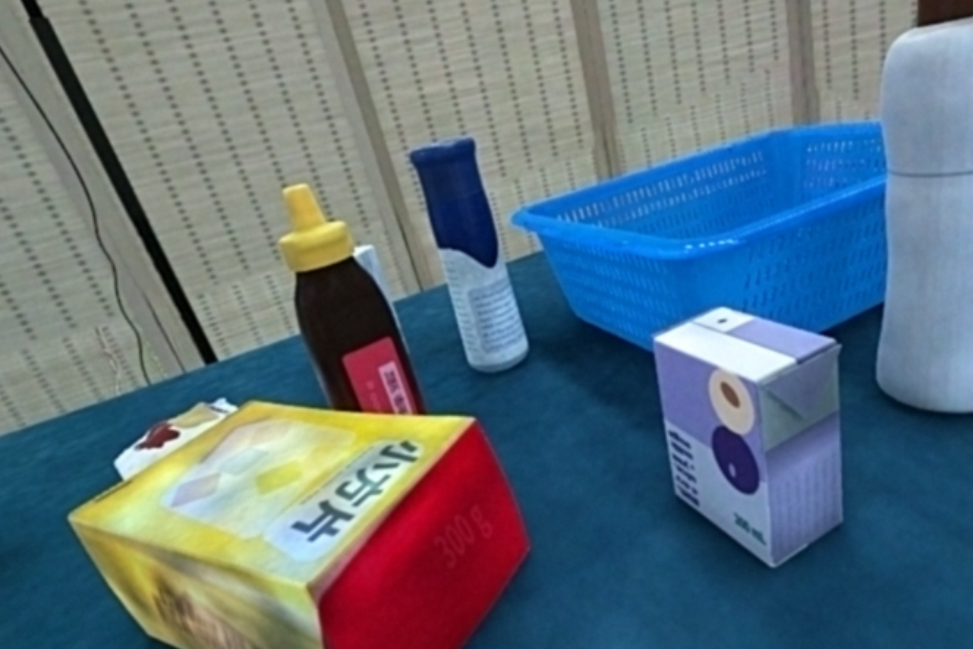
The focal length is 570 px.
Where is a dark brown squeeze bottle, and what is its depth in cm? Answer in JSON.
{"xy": [328, 305], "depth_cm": 33.5}
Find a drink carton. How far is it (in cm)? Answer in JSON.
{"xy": [743, 394], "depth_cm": 20.9}
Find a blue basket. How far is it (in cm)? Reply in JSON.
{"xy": [834, 238], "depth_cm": 35.7}
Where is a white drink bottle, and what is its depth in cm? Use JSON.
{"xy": [969, 69], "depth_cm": 23.2}
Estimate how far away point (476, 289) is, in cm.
43.6
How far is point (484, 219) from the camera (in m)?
0.425
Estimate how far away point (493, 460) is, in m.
0.252
